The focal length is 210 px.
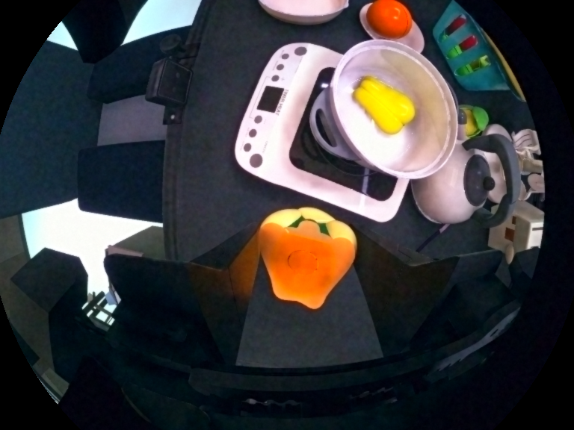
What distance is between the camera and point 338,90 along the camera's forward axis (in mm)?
167

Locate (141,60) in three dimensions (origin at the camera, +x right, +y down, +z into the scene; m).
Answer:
(-0.328, -0.350, 0.285)

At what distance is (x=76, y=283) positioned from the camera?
2.5 centimetres

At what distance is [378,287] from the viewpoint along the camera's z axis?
77 mm

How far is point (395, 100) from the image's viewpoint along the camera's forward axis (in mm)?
146

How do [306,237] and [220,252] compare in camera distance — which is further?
[306,237]

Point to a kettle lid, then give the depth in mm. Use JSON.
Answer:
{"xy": [475, 187], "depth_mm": 149}

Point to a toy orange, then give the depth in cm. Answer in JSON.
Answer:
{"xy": [388, 25], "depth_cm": 14.0}

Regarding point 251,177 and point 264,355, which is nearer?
point 251,177

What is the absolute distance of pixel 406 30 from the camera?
141mm

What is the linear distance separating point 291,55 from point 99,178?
1.610 feet

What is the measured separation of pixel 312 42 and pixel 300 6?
0.223 ft

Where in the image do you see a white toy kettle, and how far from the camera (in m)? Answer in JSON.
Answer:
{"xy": [436, 190], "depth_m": 0.181}

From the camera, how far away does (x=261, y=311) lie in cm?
26.0

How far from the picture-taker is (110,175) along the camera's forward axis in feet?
1.12

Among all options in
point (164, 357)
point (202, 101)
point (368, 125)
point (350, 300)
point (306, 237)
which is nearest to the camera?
point (164, 357)

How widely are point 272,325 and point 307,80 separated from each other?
0.31m

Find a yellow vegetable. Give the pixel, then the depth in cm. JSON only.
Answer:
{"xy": [380, 96], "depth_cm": 15.0}

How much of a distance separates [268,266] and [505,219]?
226 mm

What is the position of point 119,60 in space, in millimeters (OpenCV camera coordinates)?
(-413, -381, 277)

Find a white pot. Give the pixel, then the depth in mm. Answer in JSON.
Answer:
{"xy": [425, 154], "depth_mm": 155}

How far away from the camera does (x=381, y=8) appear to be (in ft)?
0.42
